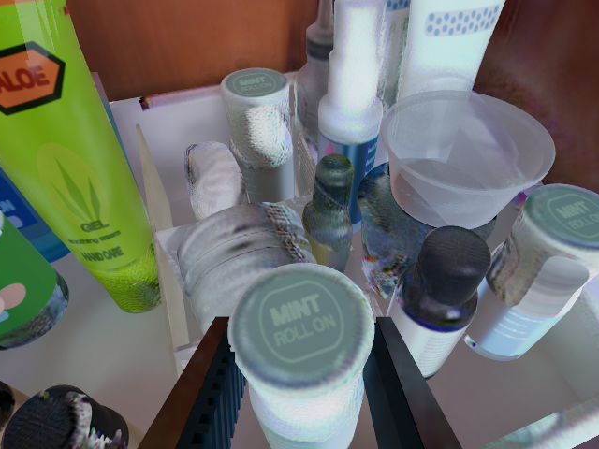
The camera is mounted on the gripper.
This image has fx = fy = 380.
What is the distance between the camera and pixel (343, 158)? Approximately 5.6 inches
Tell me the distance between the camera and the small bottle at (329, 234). Approximately 6.0 inches
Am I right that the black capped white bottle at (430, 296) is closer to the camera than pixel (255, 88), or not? Yep
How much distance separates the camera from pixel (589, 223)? Approximately 4.5 inches
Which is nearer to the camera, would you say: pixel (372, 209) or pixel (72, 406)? Pixel (72, 406)
